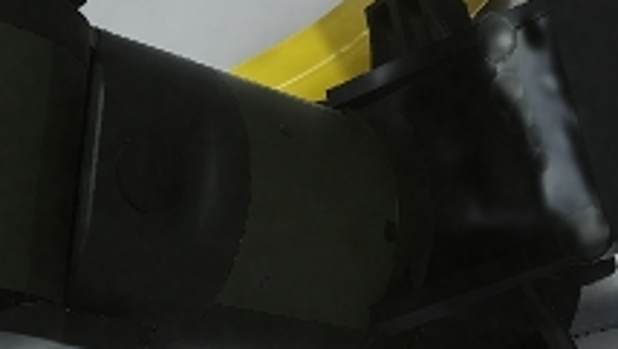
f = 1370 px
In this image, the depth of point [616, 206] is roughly 9.3 inches.
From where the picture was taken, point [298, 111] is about 10.0 inches away.
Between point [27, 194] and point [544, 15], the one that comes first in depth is point [27, 194].
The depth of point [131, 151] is 8.6 inches.
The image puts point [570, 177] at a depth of 9.6 inches.
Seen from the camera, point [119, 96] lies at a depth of 8.6 inches.
